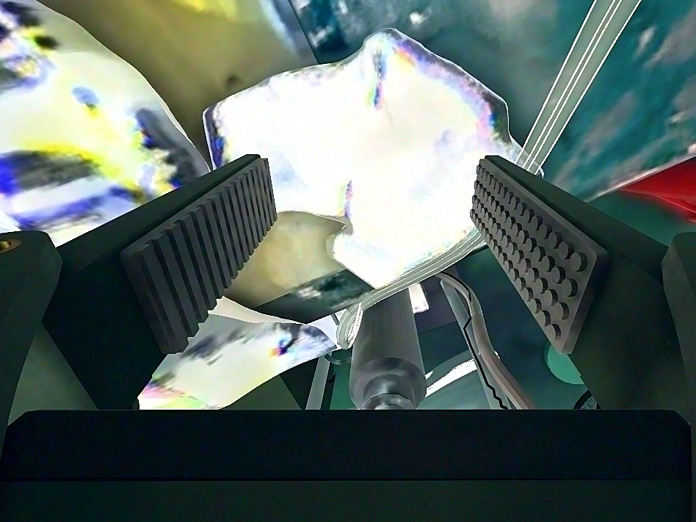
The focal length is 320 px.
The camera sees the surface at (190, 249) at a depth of 3 inches.
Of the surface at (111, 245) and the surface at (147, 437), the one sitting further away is the surface at (111, 245).
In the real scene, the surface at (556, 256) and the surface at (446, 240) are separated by 5 inches, point to point.
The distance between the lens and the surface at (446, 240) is 7 inches.
